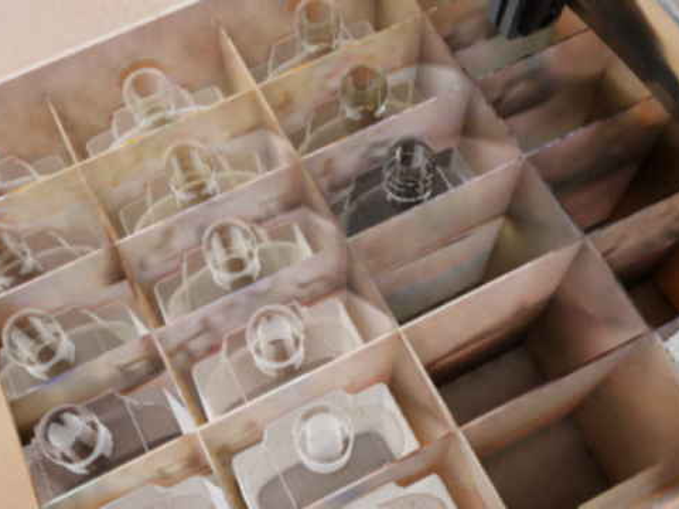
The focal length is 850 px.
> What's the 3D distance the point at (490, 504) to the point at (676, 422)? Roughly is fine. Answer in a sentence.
That's roughly 11 cm.
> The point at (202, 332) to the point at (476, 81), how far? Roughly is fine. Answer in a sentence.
I get 21 cm.
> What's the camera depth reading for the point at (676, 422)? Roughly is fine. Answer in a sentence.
Its depth is about 44 cm.
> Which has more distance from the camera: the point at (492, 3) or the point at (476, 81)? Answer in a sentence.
The point at (476, 81) sits farther back.
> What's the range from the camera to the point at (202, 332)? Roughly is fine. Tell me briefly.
About 45 cm from the camera.
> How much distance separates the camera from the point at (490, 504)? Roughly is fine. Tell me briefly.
Close to 40 cm.
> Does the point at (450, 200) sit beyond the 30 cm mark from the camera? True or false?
true
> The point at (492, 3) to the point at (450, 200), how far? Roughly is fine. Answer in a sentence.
My estimate is 14 cm.
